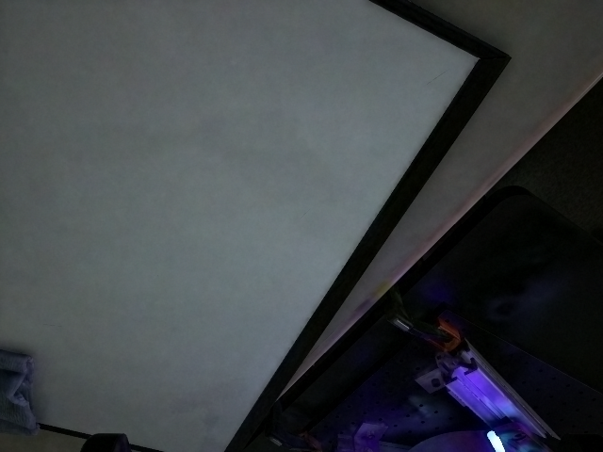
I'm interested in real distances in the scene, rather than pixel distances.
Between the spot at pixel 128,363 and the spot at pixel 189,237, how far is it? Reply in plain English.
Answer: As the crow flies, the spot at pixel 189,237 to the spot at pixel 128,363 is 186 millimeters.
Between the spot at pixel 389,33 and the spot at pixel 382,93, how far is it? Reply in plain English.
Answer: As the crow flies, the spot at pixel 382,93 to the spot at pixel 389,33 is 41 millimeters.
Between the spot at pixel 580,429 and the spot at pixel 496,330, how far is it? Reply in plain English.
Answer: As the crow flies, the spot at pixel 496,330 to the spot at pixel 580,429 is 233 millimeters.
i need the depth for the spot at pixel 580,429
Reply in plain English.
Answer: The camera's distance to the spot at pixel 580,429 comes out to 604 millimeters.
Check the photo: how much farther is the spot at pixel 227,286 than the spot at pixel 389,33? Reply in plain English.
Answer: Behind the spot at pixel 389,33, at a greater camera distance, sits the spot at pixel 227,286, by 118 millimeters.
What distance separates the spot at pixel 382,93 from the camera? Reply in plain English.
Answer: The camera is separated from the spot at pixel 382,93 by 329 millimeters.
